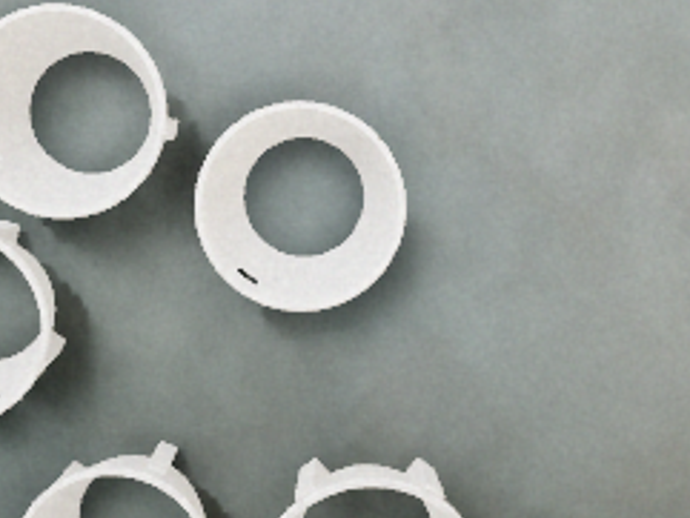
As the crow flies, the surface at column 284, row 293 to the surface at column 50, row 10 is 6.7 cm.
The camera sees the surface at column 241, row 141 at a depth of 13.7 cm.
The surface at column 284, row 293 appears at a camera distance of 14.0 cm.
